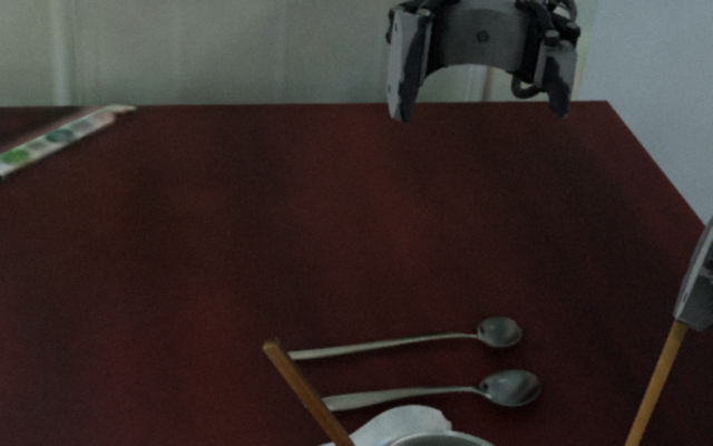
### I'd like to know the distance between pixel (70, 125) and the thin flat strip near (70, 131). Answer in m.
0.011

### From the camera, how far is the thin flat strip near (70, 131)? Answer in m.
1.044

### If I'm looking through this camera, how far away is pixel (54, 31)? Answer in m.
1.070

